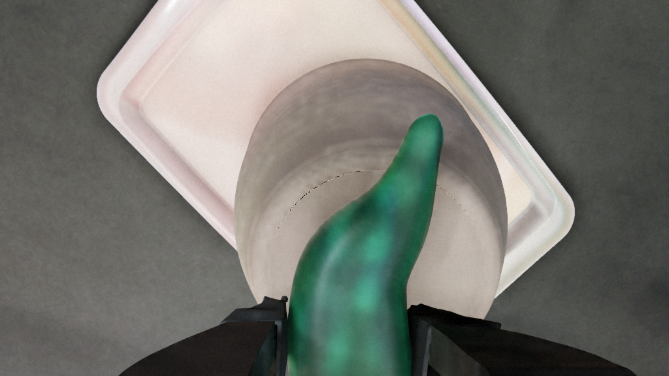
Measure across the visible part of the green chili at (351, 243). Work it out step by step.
Real size ≈ 2.8 cm
Endpoints: (310, 237), (419, 253)
Apparent size = sqrt((419 - 310)^2 + (253 - 237)^2) = 110 px
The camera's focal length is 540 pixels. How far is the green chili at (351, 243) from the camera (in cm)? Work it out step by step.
Distance from the camera = focal length * real size / apparent size = 540 * 2.8 / 110 = 13.7 cm
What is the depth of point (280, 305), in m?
0.14
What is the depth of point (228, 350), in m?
0.10
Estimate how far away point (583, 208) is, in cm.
29.0
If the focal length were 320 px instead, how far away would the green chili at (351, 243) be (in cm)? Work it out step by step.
Distance from the camera = focal length * real size / apparent size = 320 * 2.8 / 110 = 8.1 cm
